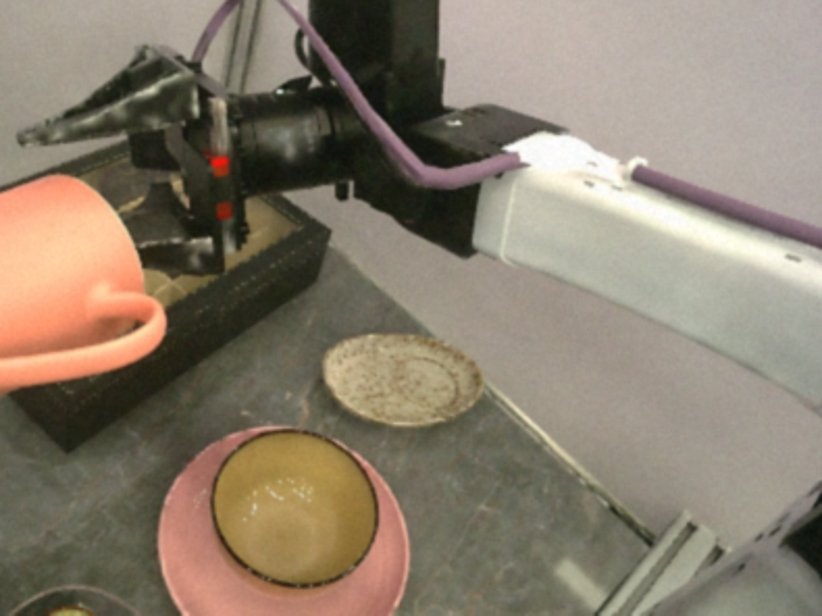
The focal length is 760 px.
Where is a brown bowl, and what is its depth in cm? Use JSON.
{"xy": [290, 483], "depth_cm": 64.6}
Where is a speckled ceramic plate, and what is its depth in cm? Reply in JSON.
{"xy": [425, 367], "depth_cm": 79.9}
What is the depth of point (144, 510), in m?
0.62
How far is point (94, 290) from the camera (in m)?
0.33
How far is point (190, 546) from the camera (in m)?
0.60
